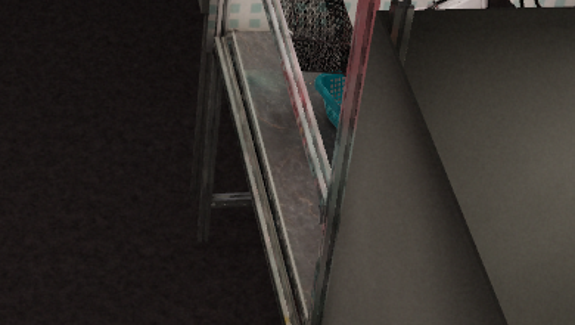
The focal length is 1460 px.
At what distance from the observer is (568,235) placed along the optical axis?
2.63 meters

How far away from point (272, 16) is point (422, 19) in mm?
881

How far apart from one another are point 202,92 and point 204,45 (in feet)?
0.54

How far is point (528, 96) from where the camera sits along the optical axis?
2.40 meters

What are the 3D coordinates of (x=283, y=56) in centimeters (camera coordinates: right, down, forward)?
(-0.8, -21.7, 300.0)

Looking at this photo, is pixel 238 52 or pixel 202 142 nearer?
pixel 238 52

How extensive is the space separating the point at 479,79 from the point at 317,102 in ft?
4.15

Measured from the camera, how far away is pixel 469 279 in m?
1.86

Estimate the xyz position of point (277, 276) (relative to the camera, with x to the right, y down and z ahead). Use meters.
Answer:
(-0.021, 0.247, 3.149)

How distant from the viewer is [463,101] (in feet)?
7.82

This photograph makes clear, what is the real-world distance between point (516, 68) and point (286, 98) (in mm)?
1298

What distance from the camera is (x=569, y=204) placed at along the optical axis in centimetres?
258.1

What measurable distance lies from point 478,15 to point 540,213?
1.522ft

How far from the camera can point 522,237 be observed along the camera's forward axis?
2.61 meters

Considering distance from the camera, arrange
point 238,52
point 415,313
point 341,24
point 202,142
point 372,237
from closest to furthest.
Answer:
point 415,313 < point 372,237 < point 341,24 < point 238,52 < point 202,142

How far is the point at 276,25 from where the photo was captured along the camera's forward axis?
3.08 metres

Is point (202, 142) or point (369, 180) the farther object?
point (202, 142)

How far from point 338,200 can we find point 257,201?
2.323 ft

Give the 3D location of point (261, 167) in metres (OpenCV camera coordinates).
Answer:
(-0.061, 0.012, 3.456)

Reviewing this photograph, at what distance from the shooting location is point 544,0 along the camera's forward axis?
3992 mm

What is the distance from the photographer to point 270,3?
314.3 centimetres

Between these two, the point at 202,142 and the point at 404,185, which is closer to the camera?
the point at 404,185

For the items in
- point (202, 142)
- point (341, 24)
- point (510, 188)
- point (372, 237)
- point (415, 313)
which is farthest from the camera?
point (202, 142)
